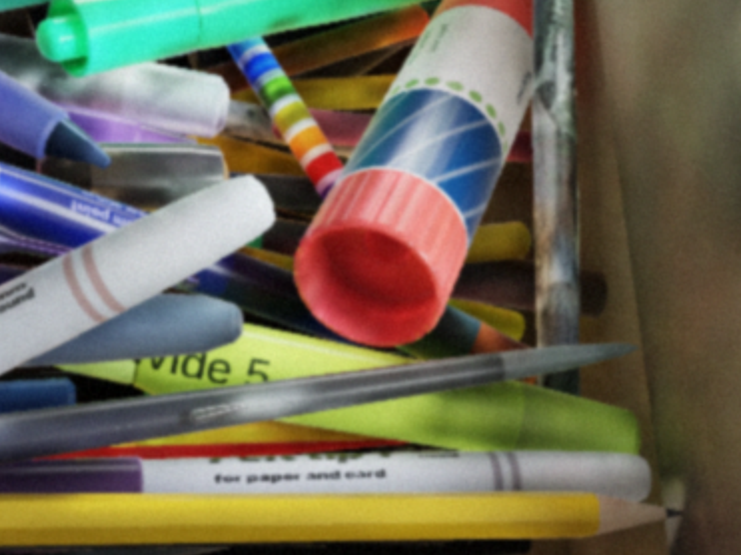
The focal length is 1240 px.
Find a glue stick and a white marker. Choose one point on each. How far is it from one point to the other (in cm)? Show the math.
Glue stick: at (470, 114), depth ≈ 22.4 cm
White marker: at (76, 288), depth ≈ 17.5 cm
Offset in the image plane ≈ 6.8 cm
Depth offset = 22.4 − 17.5 = 4.9 cm
Straight-line distance = √(offset in the image plane² + depth offset²) = √(6.8² + 4.9²) = 8.4 cm
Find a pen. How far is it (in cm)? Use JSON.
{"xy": [554, 270], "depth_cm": 23.7}
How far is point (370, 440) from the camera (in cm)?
23.1
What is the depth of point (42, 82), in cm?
22.8
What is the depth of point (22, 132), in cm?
20.9
